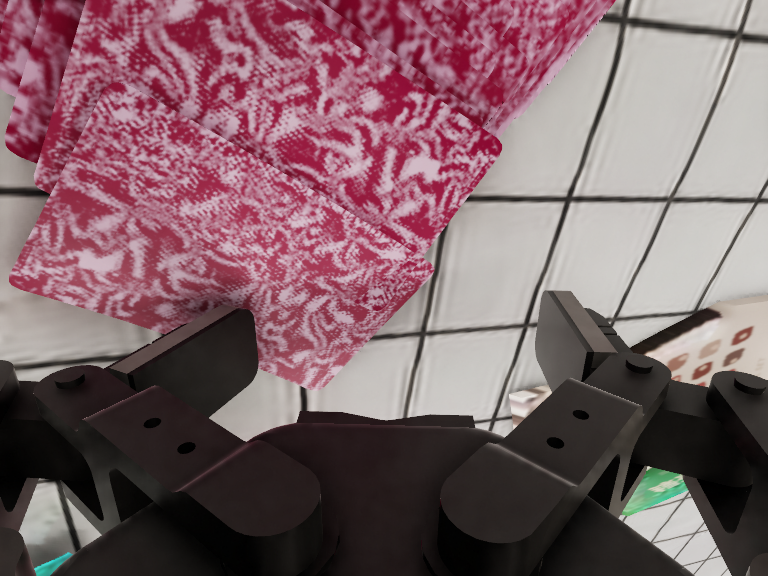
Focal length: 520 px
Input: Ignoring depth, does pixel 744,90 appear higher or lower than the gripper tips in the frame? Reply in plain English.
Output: In the frame, pixel 744,90 appears higher than the gripper tips.
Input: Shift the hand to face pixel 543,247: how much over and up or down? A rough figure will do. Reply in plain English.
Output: The gripper is lined up with pixel 543,247 once it moves 2 in right and 1 in up.
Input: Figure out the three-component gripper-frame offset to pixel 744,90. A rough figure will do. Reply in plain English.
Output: Measured from the fingertips in the gripper frame, pixel 744,90 lies 4 in right, 2 in up and 1 in forward.
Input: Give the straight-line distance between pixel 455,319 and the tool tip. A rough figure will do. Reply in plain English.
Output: Distance from the claw tips to pixel 455,319 is estimated at 1 in.
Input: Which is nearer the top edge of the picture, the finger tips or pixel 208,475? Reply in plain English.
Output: The finger tips are closer to the top edge than pixel 208,475.
